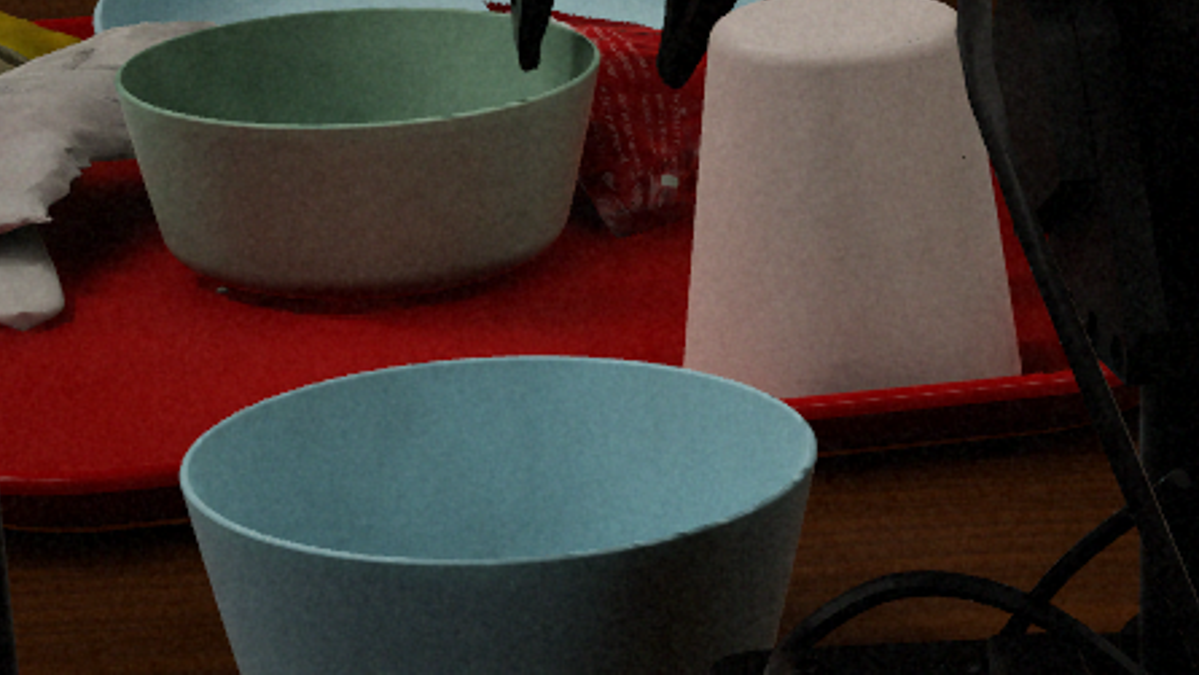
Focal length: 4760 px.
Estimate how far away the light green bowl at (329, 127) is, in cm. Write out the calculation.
Real size ≈ 10.6 cm
Edge pixels: (137, 154), (580, 154)
Size in pixels = 580 - 137 = 443 px
Distance = focal length × real size / size in pixels = 4760 × 10.6 / 443 = 113.9 cm
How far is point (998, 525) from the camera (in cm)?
98.7
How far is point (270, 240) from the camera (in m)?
1.127
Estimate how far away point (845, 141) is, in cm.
102.4
